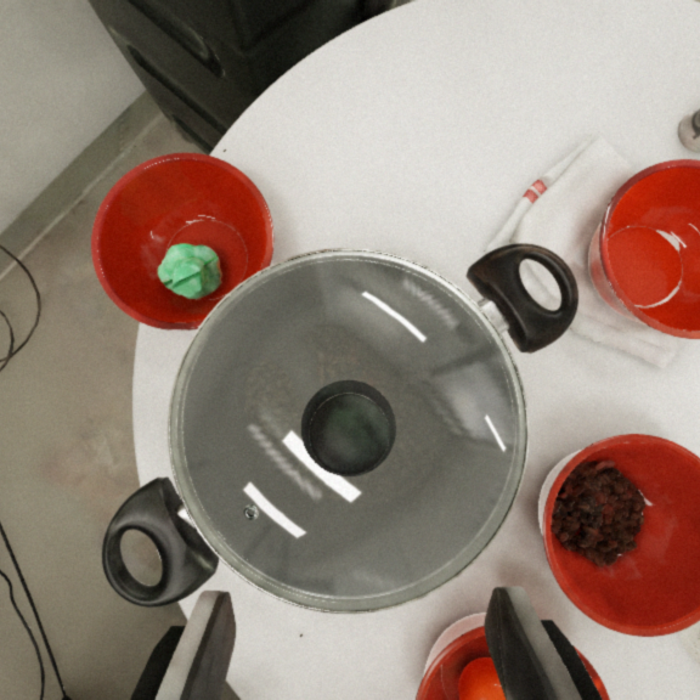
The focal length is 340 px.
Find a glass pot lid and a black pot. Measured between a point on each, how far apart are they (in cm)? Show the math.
Glass pot lid: pixel (287, 394), depth ≈ 21.4 cm
Black pot: pixel (176, 538), depth ≈ 23.4 cm
Gap across the image ≈ 13.1 cm
Depth gap = 23.4 - 21.4 = 2.0 cm
Total distance = sqrt(gap across the image^2 + depth gap^2) = sqrt(13.1^2 + 2.0^2) = 13.3 cm
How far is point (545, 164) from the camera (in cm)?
36.3
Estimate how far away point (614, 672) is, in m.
0.325
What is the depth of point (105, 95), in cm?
96.7
